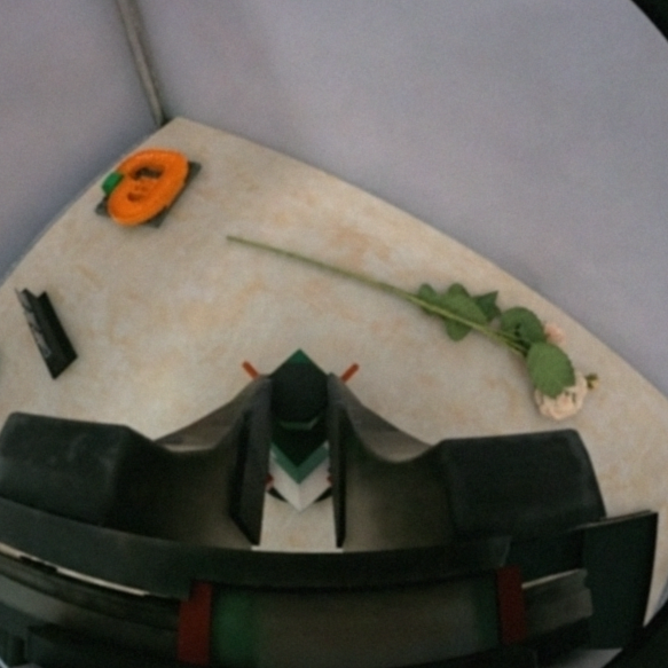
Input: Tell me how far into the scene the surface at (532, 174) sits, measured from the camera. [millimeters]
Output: 316
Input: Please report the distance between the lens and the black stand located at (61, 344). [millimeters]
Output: 364
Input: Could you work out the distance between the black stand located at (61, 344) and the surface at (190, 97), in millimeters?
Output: 448
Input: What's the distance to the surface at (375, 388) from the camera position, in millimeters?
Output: 378
